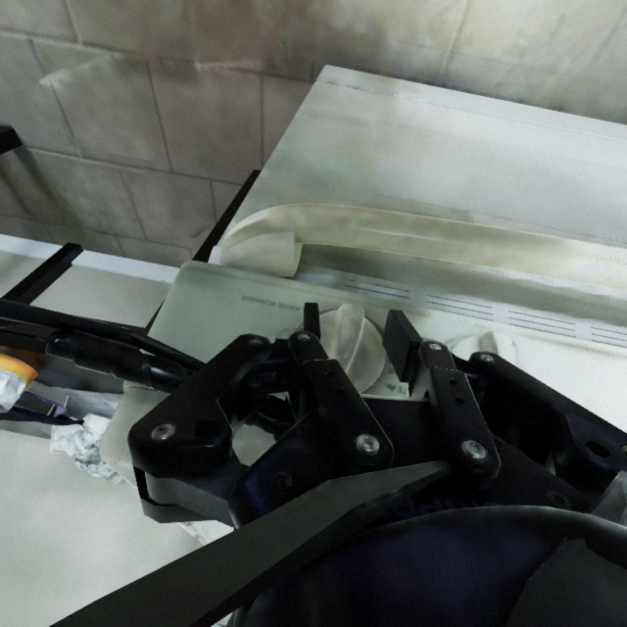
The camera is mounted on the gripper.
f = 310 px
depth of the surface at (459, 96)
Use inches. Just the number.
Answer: 26.6
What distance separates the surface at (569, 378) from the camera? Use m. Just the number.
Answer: 0.201
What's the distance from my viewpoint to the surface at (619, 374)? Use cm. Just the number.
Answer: 20.5
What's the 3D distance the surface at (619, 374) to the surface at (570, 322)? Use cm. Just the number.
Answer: 4.3
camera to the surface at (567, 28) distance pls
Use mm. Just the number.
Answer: 657
